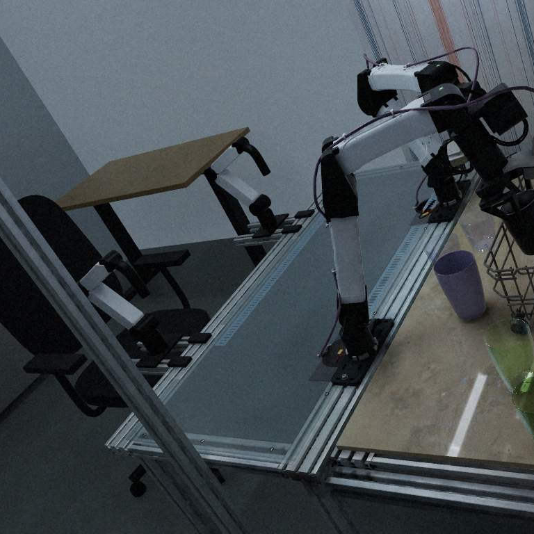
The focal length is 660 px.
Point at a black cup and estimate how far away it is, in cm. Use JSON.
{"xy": [528, 237], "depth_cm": 120.9}
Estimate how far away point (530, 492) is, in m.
1.015
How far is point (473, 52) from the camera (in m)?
1.887
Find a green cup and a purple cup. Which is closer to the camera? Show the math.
Green cup: pixel (516, 345), depth ≈ 107.4 cm
Purple cup: pixel (460, 263), depth ≈ 138.0 cm
Depths: 107.4 < 138.0
Closer: green cup
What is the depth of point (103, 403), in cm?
231.6
